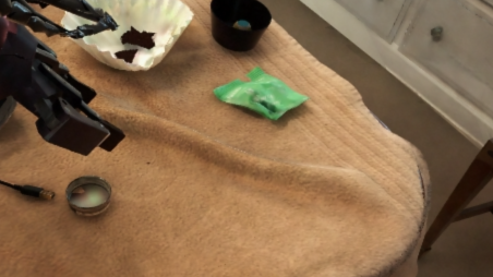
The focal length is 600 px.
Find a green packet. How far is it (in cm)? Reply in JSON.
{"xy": [267, 89], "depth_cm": 71.4}
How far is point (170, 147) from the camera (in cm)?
65.2
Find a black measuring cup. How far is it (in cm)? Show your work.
Position in the image: (250, 12)
Edges: (210, 2), (266, 30)
Span in the image = √((266 − 210)² + (30 − 2)²) = 63 px
Physical span ≈ 8.5 cm
Distance = focal length × physical span / span in the image = 600 × 8.5 / 63 = 81.0 cm
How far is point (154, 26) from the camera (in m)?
0.79
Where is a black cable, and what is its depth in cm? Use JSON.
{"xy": [36, 193], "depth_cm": 58.6}
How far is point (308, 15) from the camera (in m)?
2.31
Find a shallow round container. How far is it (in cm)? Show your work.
Position in the image: (95, 187)
Edges: (65, 195), (111, 195)
Span in the image = 111 − 65 = 46 px
Physical span ≈ 4.5 cm
Distance = focal length × physical span / span in the image = 600 × 4.5 / 46 = 58.7 cm
